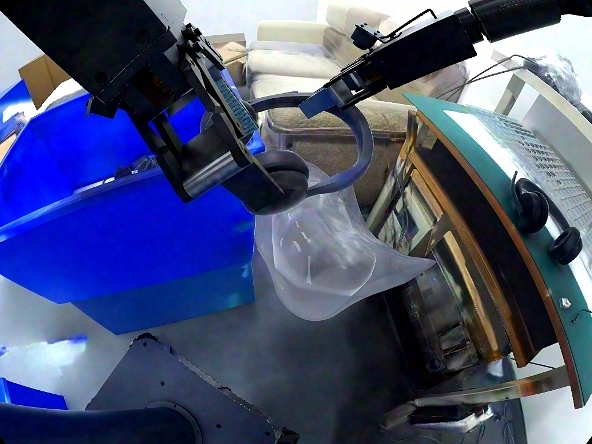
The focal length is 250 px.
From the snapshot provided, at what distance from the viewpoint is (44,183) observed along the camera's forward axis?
531mm

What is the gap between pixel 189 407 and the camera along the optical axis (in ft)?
1.591

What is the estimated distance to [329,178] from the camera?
223 mm

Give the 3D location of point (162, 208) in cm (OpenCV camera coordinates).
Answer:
(-22.8, -2.3, 38.8)

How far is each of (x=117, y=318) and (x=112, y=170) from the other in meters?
0.541

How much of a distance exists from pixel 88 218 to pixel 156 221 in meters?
0.129

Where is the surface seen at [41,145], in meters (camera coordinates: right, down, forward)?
(-0.877, -0.264, 0.518)

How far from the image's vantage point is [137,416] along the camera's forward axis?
0.298 m

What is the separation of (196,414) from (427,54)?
79.9 centimetres

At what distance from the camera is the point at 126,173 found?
2.383 feet

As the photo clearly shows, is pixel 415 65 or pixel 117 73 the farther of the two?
pixel 415 65

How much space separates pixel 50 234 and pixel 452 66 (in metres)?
1.446

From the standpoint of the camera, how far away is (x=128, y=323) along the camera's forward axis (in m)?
0.736

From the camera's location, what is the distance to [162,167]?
0.314 ft

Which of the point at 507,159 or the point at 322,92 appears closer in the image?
the point at 322,92

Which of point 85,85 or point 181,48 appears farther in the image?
point 181,48

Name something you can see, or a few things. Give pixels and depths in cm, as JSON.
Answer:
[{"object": "white sheet", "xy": [494, 152], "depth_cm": 43.2}]

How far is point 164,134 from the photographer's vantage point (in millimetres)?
105
